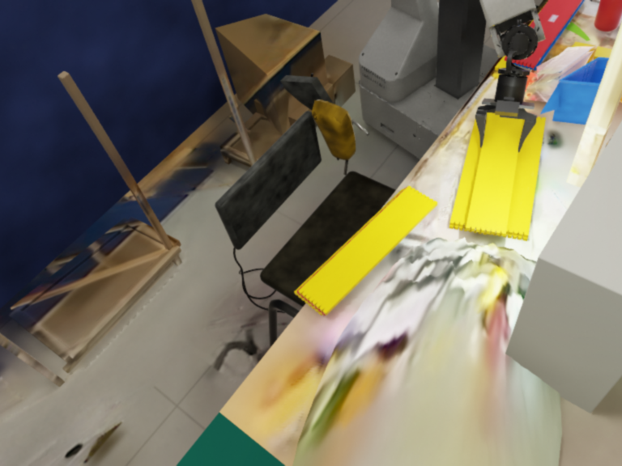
The range from the camera to the red bottle at [607, 19] is 1.4 meters.
The range from the camera to pixel [210, 9] is 2.3 meters.
Along the camera's viewing axis, pixel [336, 253] is 1.1 meters out.
The distance from pixel [485, 53] to the red bottle at [607, 19] is 0.8 meters.
Of pixel [62, 10] and pixel [489, 165], nearest the camera position is pixel [489, 165].
Behind pixel [503, 48], at a greater camera distance, sits pixel [32, 128], by 0.8 meters.
